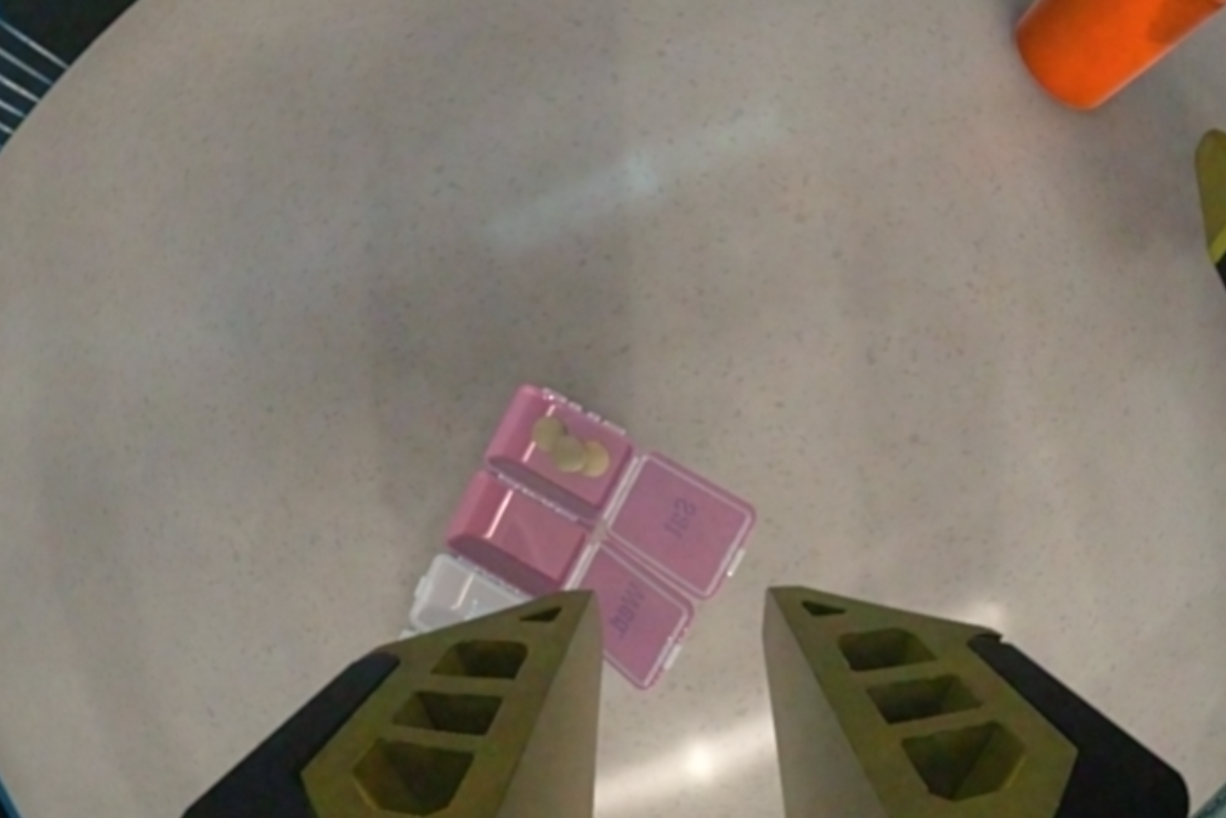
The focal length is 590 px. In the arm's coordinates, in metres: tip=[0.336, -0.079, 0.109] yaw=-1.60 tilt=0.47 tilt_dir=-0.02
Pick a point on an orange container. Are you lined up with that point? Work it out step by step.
Orange container: pixel (1077, 26)
Going straight down, the gripper lands at: (677, 545)
Gap right in the image ≈ 0.155 m
Gap up in the image ≈ 0.173 m
Image right, in the arm's axes = (cos(yaw), sin(yaw)) = (cos(-1.60), sin(-1.60)) = (-0.029, -1.000)
Image up, in the arm's axes = (-sin(yaw), cos(yaw)) = (1.000, -0.029)
Move = gap right × image right + gap up × image up = 0.155 × (-0.029, -1.000) + 0.173 × (1.000, -0.029) = (0.169, -0.160) m
Target = tip + move = (0.336, -0.079) + (0.169, -0.160) = (0.505, -0.239) m
Length of the move = √(0.169² + (-0.160)²) = 0.233 m
Lined up (within 0.02 m)? 0.233 ≥ 0.02, so no
